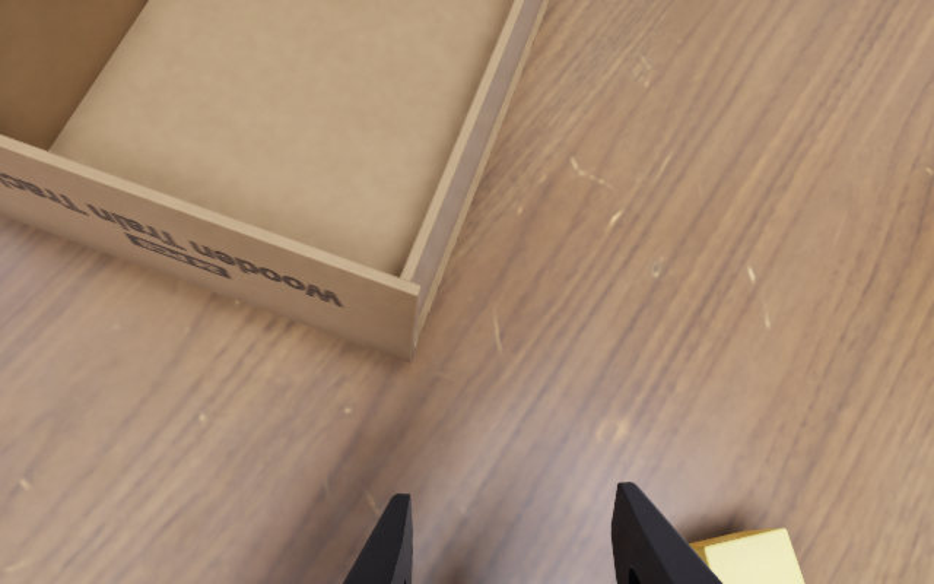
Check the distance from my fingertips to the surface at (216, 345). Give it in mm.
134
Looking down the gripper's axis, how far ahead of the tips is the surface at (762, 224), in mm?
147
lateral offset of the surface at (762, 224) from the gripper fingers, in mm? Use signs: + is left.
-103
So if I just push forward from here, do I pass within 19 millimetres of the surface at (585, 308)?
No
